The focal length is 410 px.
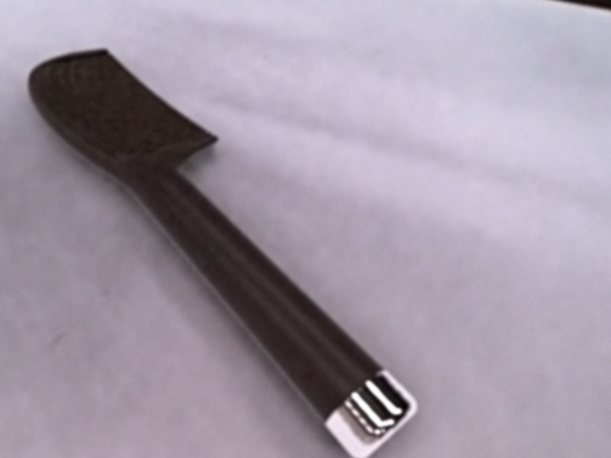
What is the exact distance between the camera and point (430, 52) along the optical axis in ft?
0.893

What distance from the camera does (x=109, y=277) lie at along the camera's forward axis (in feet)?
0.387

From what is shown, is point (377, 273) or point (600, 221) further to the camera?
point (600, 221)

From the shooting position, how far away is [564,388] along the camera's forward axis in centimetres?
13.4

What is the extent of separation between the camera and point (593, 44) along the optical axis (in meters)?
0.312

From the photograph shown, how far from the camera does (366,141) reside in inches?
7.74

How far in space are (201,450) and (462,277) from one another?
0.330 ft

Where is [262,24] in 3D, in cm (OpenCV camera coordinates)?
(-3.2, -13.0, 26.4)

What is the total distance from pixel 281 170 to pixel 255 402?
0.310ft

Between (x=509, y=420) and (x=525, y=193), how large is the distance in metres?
0.100

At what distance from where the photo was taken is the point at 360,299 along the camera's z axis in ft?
0.449

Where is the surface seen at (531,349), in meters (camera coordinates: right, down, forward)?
(0.060, 0.035, 0.140)

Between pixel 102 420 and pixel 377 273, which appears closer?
pixel 102 420

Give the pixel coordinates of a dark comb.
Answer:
[361, 411]

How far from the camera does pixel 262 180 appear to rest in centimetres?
16.4

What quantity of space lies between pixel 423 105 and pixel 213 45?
119mm

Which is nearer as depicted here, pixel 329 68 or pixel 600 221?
pixel 600 221

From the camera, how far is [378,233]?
15.9 cm
